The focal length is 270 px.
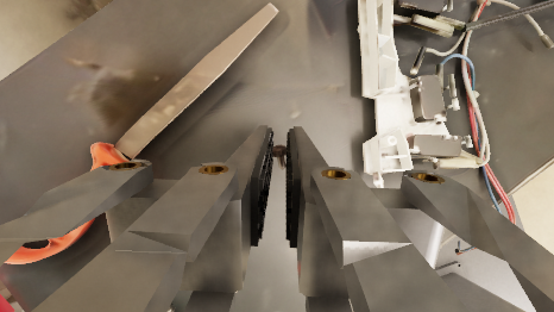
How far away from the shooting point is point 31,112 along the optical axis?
7.38 inches

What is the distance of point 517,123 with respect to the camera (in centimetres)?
19.5

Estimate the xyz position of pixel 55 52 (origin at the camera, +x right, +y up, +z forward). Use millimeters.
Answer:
(-156, 72, 190)

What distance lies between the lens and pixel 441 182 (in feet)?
0.166

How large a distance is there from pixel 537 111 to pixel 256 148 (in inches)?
8.88

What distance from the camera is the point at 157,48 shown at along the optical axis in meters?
0.192

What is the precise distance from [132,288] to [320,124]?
0.177 metres

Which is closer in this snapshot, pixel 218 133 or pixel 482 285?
pixel 218 133

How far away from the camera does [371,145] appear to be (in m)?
0.172

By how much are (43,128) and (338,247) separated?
0.232 metres

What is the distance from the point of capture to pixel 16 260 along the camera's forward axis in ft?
0.537

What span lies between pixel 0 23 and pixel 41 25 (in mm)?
145

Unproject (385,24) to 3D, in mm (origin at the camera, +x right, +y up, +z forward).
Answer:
(70, 83, 173)

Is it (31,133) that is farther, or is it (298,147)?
(31,133)

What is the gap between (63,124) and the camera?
18.7cm

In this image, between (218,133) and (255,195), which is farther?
(218,133)

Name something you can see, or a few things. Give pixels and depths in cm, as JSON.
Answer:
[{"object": "door switch assembly", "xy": [401, 113], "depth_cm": 17.6}]

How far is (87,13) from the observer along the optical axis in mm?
996
